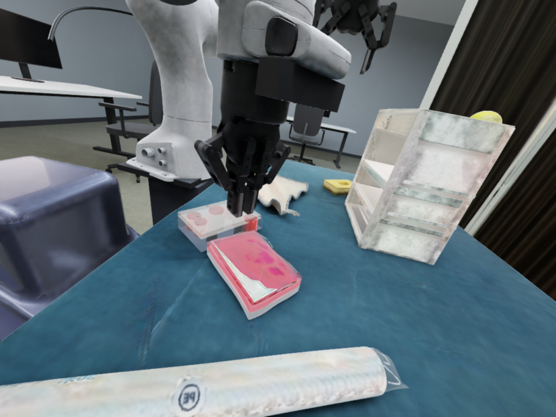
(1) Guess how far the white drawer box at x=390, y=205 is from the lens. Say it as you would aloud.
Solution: Three hundred sixty millimetres
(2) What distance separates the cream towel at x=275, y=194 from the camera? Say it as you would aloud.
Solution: Five hundred one millimetres
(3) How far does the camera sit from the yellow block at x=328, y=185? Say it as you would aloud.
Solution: Six hundred fifty-eight millimetres
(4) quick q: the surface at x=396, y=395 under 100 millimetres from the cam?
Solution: No
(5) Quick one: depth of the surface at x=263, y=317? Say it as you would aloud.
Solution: Two hundred thirty-six millimetres
